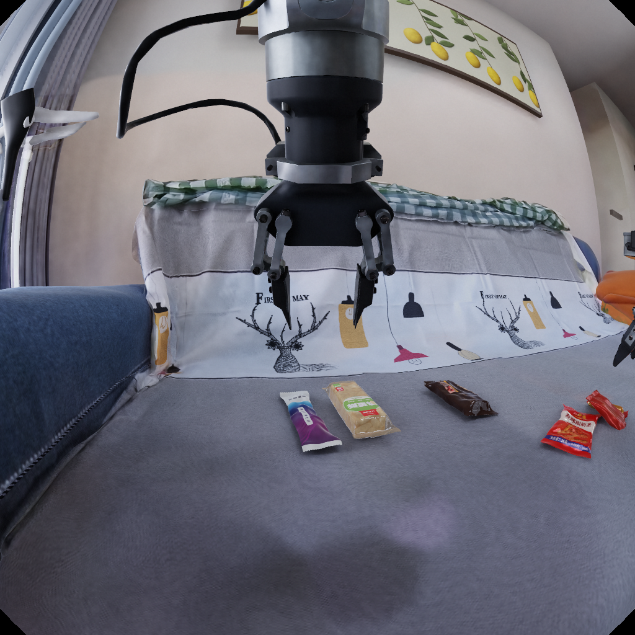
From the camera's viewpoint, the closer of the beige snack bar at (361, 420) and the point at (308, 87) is the point at (308, 87).
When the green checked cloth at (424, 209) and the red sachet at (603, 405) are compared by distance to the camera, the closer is the red sachet.
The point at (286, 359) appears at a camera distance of 591 mm.
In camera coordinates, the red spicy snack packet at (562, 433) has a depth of 232 mm.
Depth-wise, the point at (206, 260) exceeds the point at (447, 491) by 426 mm.
